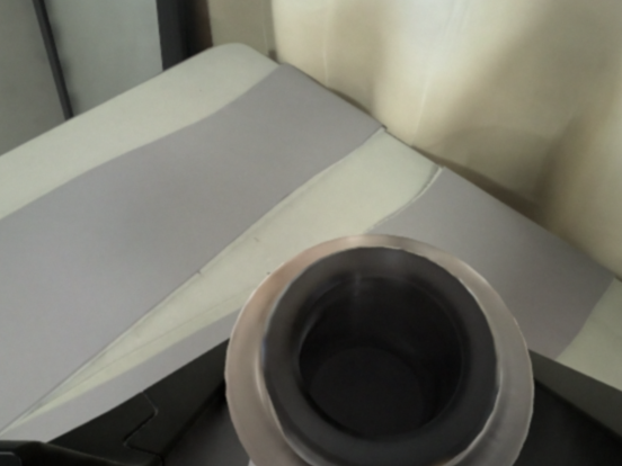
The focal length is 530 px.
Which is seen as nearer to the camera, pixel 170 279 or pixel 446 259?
pixel 446 259

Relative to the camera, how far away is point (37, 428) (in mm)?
404

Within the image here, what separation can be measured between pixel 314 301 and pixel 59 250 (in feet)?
1.626

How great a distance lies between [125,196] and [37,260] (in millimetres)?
104

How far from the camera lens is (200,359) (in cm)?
8.7

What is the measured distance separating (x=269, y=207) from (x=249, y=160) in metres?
0.071

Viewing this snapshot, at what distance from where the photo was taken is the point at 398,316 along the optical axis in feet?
0.271

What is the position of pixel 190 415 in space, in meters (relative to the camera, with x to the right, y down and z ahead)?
(-0.015, 0.023, 0.066)

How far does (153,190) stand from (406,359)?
0.494 m

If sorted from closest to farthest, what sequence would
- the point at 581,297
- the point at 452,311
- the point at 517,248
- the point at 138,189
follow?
the point at 452,311 < the point at 581,297 < the point at 517,248 < the point at 138,189

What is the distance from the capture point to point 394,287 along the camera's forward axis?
75 millimetres

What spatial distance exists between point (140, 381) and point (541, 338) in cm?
32.6

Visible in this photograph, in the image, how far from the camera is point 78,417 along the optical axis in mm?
408

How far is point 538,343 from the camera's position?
1.426 ft

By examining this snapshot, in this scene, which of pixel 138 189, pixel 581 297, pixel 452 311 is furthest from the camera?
pixel 138 189

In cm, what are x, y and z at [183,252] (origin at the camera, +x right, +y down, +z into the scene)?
(-12.1, 1.9, 50.2)

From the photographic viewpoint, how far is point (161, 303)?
46.9cm

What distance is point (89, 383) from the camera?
425 millimetres

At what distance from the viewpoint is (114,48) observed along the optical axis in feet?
3.223

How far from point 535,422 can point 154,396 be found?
0.180 ft

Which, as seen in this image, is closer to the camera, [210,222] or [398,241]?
[398,241]

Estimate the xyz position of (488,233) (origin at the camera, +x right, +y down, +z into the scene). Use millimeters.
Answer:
(166, 1, 506)

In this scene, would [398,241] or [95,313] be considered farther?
[95,313]
